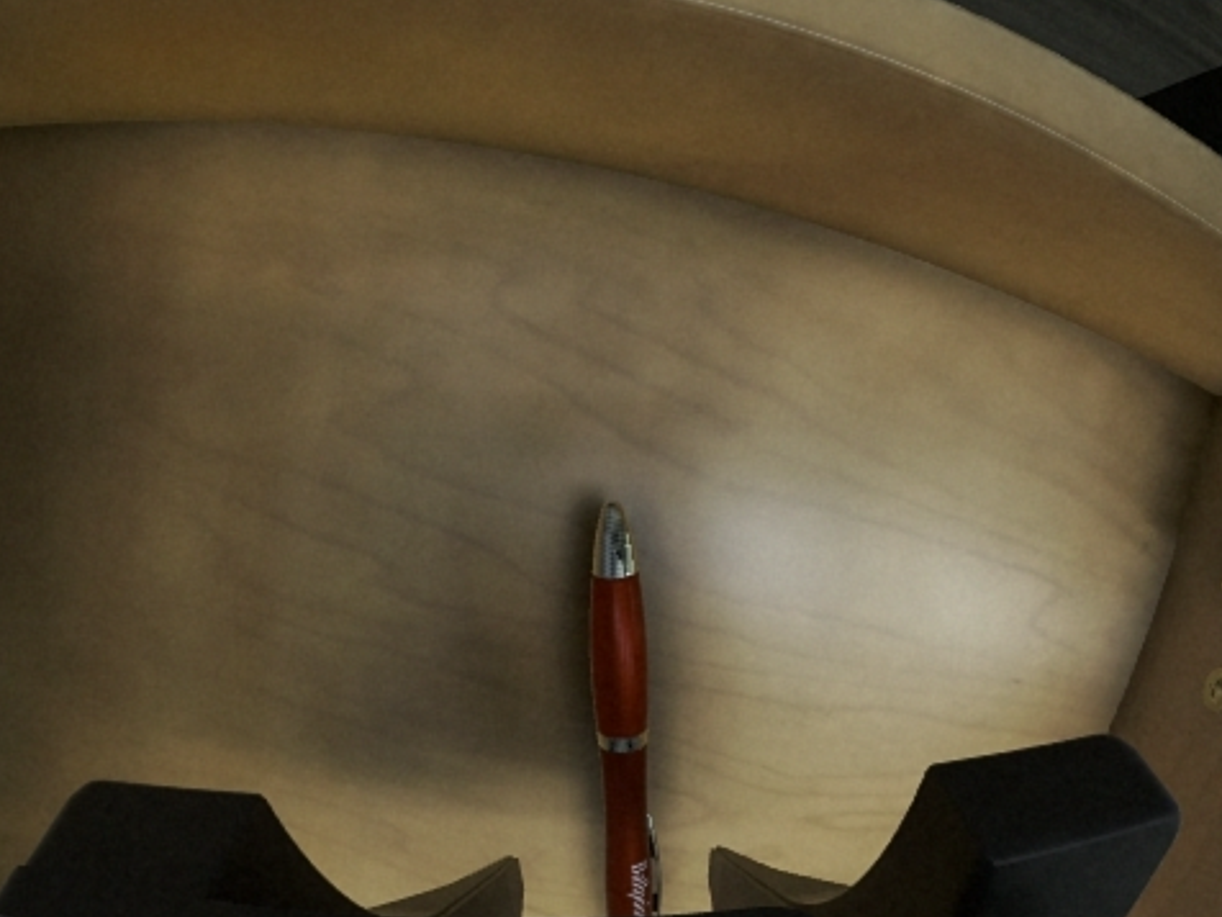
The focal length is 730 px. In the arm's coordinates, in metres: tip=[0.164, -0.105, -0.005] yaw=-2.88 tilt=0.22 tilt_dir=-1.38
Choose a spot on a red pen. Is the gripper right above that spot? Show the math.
Red pen: at (619, 779)
Where the gripper would land: (612, 820)
Gap right in the picture ≈ 0.002 m
Gap up in the picture ≈ 0.013 m
Picture right, in the arm's axes = (cos(yaw), sin(yaw)) = (cos(-2.88), sin(-2.88)) = (-0.966, -0.259)
Picture up, in the arm's axes = (-sin(yaw), cos(yaw)) = (0.259, -0.966)
Move = gap right × picture right + gap up × picture up = 0.002 × (-0.966, -0.259) + 0.013 × (0.259, -0.966) = (0.001, -0.013) m
New position = tip + move = (0.164, -0.105) + (0.001, -0.013) = (0.165, -0.118) m
Distance to move = √(0.001² + (-0.013)²) = 0.013 m
Lined up (within 0.02 m)? 0.013 < 0.02, so yes
